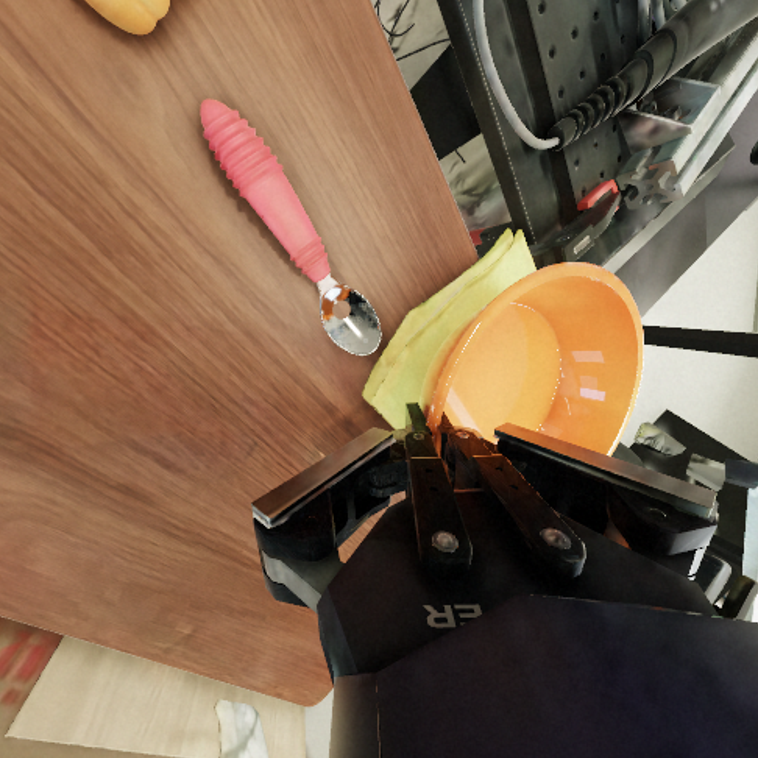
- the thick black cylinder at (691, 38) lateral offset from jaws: 18.8 cm right
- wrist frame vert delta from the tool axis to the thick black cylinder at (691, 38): 23.0 cm up
